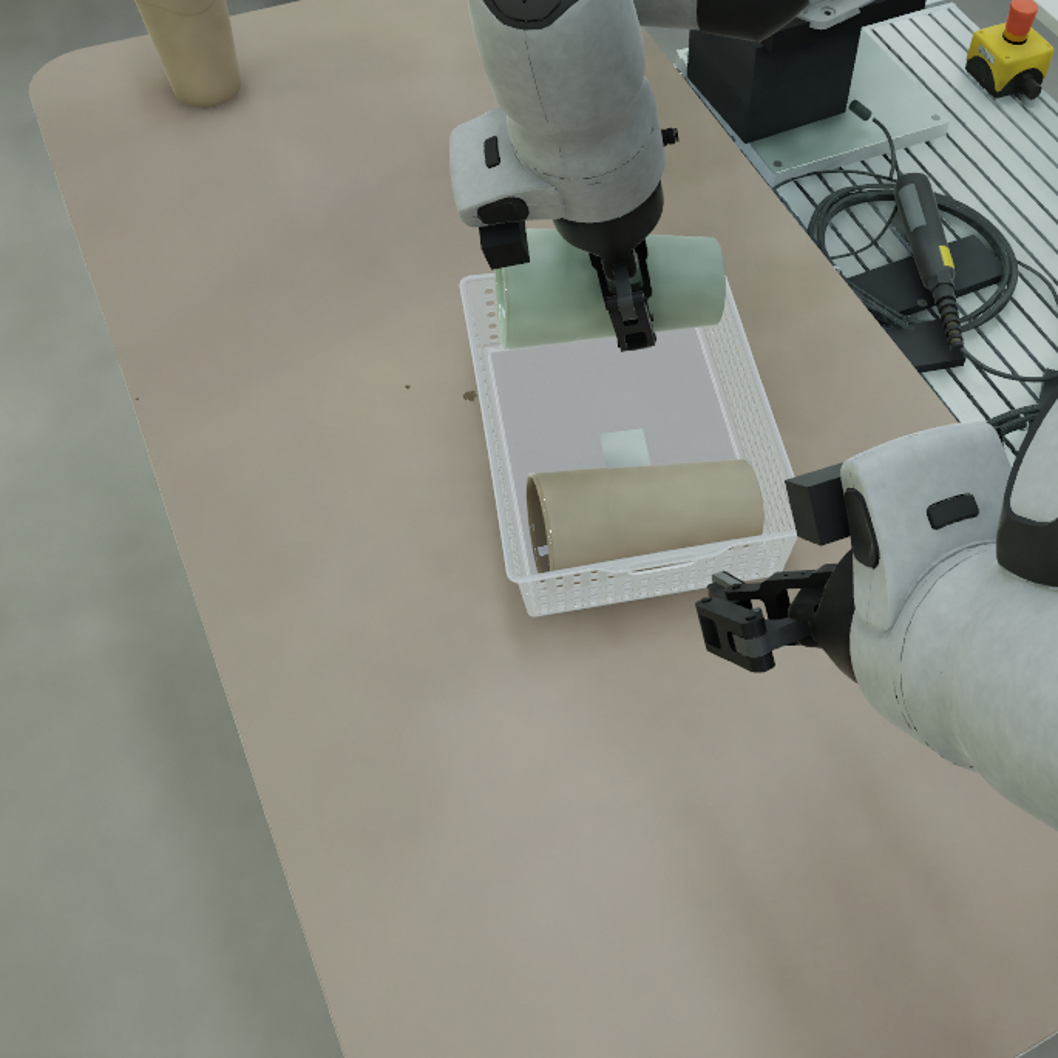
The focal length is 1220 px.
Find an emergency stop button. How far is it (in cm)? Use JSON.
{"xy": [1009, 54], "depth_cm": 149.3}
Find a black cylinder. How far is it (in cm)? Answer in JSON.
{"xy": [927, 257], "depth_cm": 128.6}
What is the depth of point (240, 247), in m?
1.085
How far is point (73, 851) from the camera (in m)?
1.669
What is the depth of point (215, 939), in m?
1.612
